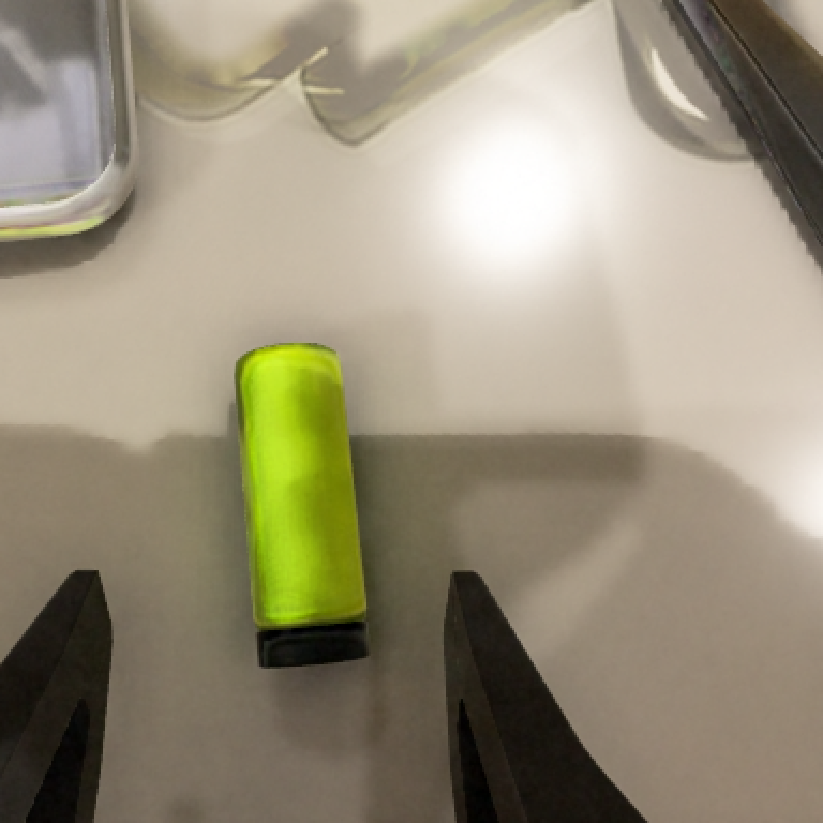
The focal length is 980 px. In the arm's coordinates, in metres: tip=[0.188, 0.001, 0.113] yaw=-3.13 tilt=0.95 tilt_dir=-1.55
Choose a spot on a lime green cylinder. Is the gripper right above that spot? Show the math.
Lime green cylinder: pixel (290, 609)
Where the gripper would land: (283, 599)
Gap right in the image ≈ 0.001 m
Gap up in the image ≈ -0.001 m
Image right, in the arm's axes = (cos(yaw), sin(yaw)) = (cos(-3.13), sin(-3.13)) = (-1.000, -0.012)
Image up, in the arm's axes = (-sin(yaw), cos(yaw)) = (0.012, -1.000)
Move = gap right · image right + gap up · image up = 0.001 · (-1.000, -0.012) + (-0.001) · (0.012, -1.000) = (-0.001, 0.001) m
Target = tip + move = (0.188, 0.001) + (-0.001, 0.001) = (0.187, 0.002) m
Distance to move = √((-0.001)² + 0.001²) = 0.001 m
Lined up (within 0.02 m)? 0.001 < 0.02, so yes
